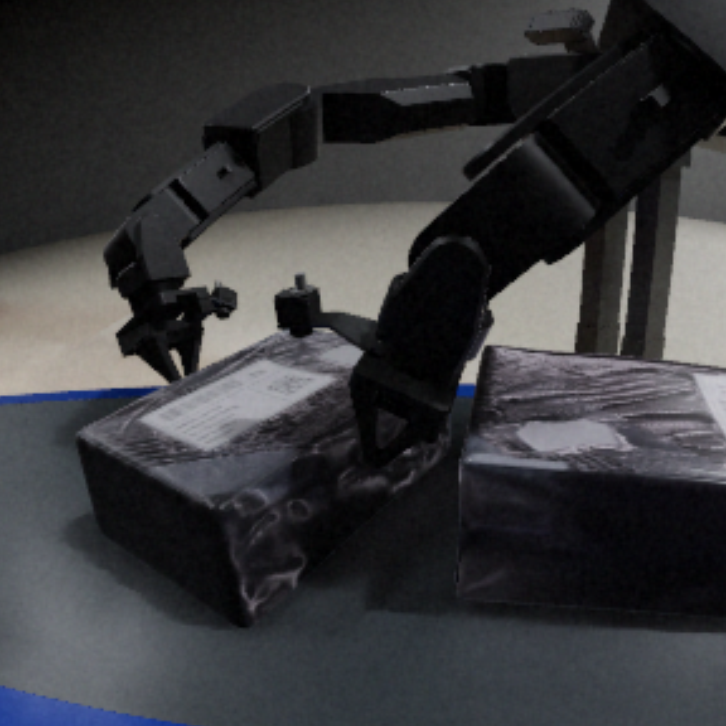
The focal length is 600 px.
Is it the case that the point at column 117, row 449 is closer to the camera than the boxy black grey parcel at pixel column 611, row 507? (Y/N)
N.
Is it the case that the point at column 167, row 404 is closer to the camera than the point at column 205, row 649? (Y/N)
N.
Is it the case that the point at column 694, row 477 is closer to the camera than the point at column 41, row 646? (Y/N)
Y.
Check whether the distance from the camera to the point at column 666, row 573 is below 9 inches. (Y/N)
N.
